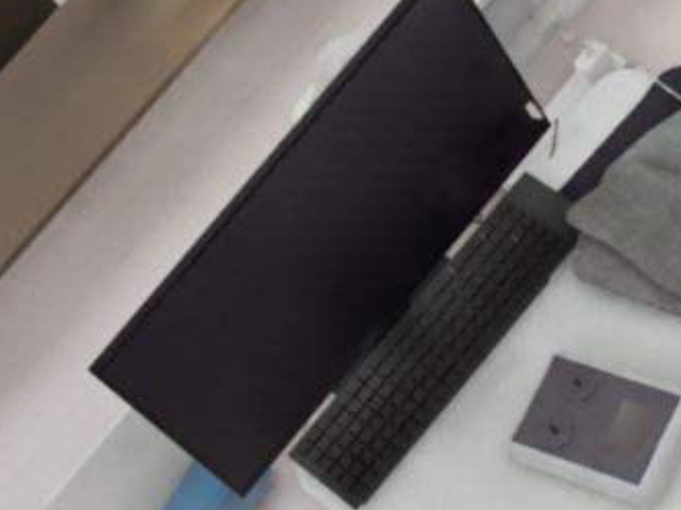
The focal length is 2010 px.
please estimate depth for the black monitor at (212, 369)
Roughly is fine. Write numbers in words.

two hundred twelve centimetres

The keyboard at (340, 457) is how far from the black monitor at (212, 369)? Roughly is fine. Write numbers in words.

twenty-five centimetres

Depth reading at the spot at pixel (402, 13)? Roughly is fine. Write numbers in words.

two hundred six centimetres

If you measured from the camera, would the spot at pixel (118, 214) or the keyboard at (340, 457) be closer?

the keyboard at (340, 457)

